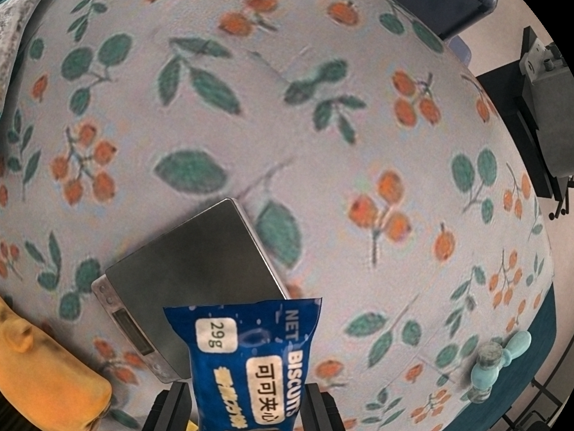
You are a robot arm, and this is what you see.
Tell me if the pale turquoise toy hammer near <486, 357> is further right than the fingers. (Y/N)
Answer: Y
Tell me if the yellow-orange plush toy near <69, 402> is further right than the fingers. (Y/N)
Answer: N
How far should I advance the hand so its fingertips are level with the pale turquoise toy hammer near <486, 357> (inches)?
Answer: around 1.6 inches
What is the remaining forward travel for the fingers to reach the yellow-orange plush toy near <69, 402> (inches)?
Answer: around 0.3 inches
